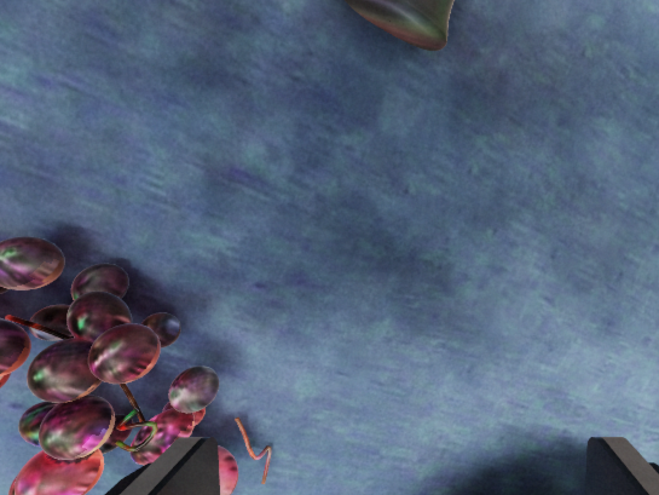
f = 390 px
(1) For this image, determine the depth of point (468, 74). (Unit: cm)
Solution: 13.6 centimeters
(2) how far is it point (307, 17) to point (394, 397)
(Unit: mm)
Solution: 153 millimeters
